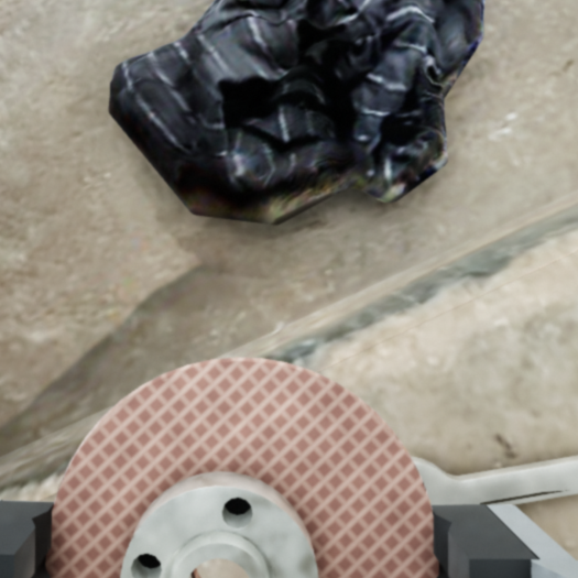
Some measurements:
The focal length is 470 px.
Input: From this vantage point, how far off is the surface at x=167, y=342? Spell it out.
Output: twenty-three centimetres
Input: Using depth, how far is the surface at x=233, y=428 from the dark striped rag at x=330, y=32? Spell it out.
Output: seventeen centimetres
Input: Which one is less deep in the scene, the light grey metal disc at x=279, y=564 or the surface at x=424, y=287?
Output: the light grey metal disc at x=279, y=564
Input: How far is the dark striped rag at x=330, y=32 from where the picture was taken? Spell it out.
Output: nineteen centimetres
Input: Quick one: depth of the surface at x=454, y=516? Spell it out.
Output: eight centimetres
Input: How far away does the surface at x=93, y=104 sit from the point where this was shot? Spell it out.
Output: twenty-three centimetres
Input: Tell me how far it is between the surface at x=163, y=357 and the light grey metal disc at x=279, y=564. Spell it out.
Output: seventeen centimetres
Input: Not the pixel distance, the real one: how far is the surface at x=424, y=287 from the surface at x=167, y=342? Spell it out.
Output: twelve centimetres
